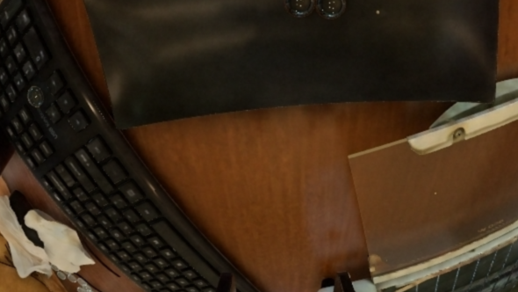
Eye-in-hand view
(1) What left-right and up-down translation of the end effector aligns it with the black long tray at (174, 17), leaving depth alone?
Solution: Left 70 millimeters / up 152 millimeters
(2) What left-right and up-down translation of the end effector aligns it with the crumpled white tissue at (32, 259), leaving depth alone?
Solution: Left 389 millimeters / down 143 millimeters
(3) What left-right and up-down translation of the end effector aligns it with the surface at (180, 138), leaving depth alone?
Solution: Left 81 millimeters / up 65 millimeters
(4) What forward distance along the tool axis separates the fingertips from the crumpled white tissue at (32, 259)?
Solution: 119 millimeters
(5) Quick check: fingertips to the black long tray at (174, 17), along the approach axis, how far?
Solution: 44 millimeters
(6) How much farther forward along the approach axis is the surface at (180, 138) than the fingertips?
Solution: 82 millimeters
